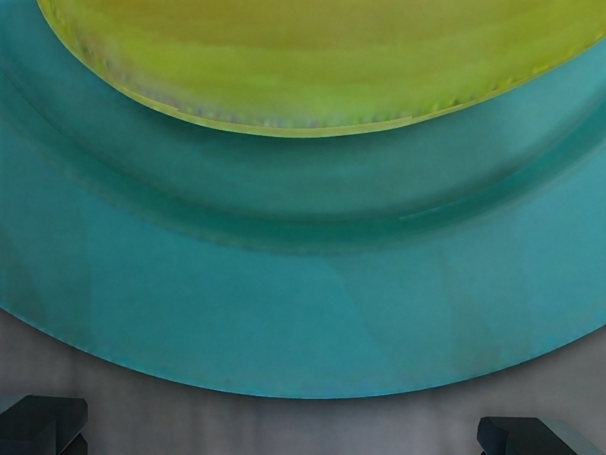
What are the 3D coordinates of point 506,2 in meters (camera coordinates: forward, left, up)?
(0.051, -0.024, 0.027)

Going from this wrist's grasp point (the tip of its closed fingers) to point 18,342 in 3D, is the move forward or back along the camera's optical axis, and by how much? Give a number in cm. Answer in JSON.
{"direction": "forward", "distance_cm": 1.8}

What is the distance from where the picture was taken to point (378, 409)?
10.1 centimetres

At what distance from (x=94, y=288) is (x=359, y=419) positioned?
0.067 metres

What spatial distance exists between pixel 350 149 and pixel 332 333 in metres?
0.040

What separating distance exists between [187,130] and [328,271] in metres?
0.045

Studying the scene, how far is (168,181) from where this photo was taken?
9.6cm

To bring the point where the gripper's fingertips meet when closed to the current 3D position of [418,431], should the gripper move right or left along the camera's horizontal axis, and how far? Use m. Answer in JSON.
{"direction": "right", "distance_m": 0.031}

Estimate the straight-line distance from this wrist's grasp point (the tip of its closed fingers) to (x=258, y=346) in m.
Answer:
0.018

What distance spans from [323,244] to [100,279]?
1.84 inches

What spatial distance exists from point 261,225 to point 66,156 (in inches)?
1.76

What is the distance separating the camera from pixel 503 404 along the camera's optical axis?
0.101 meters

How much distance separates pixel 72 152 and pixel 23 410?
0.171 feet

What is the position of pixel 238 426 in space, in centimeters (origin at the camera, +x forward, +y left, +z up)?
(10.1, 1.5, -4.7)

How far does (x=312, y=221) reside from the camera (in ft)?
0.312

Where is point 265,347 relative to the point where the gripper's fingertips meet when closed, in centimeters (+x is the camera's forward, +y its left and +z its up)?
(0.3, 0.4, 1.7)

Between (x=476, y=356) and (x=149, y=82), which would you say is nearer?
(x=149, y=82)

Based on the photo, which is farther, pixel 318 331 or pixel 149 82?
pixel 318 331

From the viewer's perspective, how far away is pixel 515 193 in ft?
0.296

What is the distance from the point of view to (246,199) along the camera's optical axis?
0.096m

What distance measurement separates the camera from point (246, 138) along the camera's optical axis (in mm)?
96

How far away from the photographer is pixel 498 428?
2.97 inches

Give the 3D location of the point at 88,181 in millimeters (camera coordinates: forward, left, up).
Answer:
(90, 45, 10)

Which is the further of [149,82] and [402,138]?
[402,138]

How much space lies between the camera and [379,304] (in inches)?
3.46
